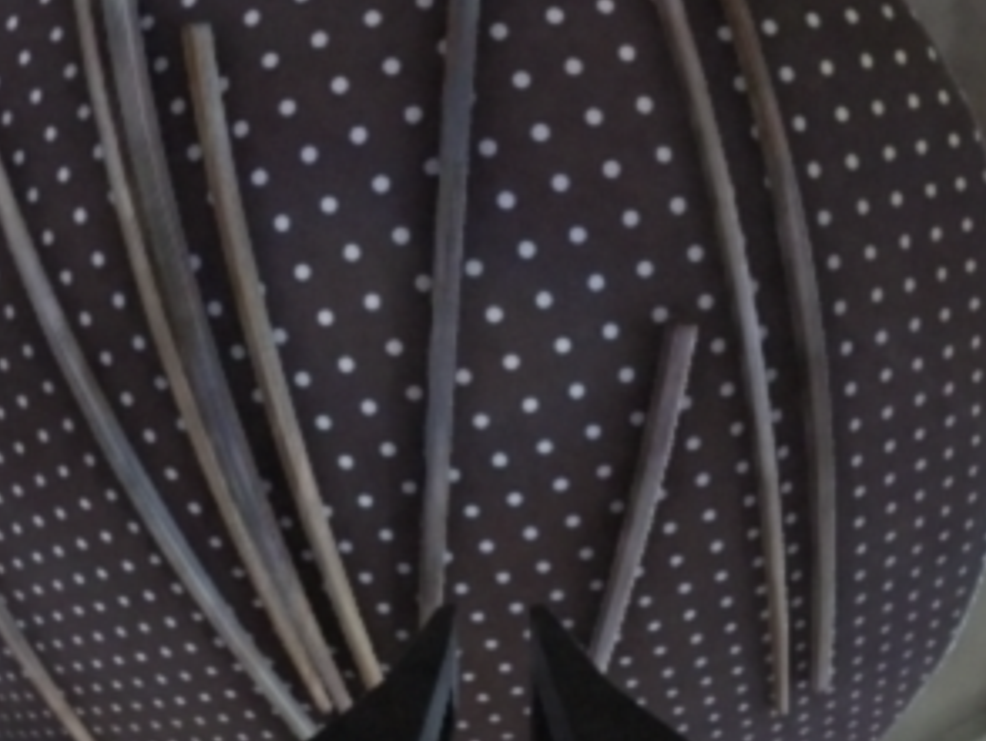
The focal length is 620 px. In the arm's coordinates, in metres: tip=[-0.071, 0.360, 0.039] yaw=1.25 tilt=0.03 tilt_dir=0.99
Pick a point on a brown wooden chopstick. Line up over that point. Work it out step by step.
Brown wooden chopstick: at (283, 417)
Where the gripper would land: (486, 497)
Offset right in the image ≈ -0.049 m
Offset up in the image ≈ 0.026 m
Image right, in the arm's axes = (cos(yaw), sin(yaw)) = (cos(1.25), sin(1.25)) = (0.315, 0.949)
Image up, in the arm's axes = (-sin(yaw), cos(yaw)) = (-0.949, 0.315)
Move = offset right × image right + offset up × image up = -0.049 × (0.315, 0.949) + 0.026 × (-0.949, 0.315) = (-0.040, -0.038) m
Goal = tip + move = (-0.071, 0.360) + (-0.040, -0.038) = (-0.111, 0.322) m
Length of the move = √((-0.040)² + (-0.038)²) = 0.055 m
Lined up before the move (within 0.02 m)? 0.055 ≥ 0.02, so no
